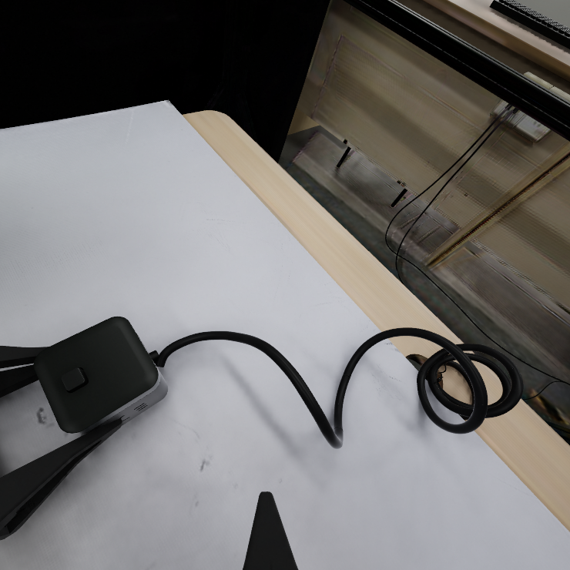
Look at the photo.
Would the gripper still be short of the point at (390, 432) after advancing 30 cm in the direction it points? no
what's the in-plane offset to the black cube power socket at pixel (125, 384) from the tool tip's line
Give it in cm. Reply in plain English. Just 8.8 cm left and 1.2 cm up.
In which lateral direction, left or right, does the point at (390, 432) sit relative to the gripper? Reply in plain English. It's right for the point at (390, 432).
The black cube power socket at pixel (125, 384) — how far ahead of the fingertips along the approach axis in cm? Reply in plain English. 6.5 cm ahead.
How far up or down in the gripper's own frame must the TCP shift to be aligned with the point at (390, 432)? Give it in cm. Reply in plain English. You'd move 7.5 cm down.
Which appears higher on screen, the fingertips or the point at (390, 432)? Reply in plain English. In the picture, the point at (390, 432) appears higher than the fingertips.
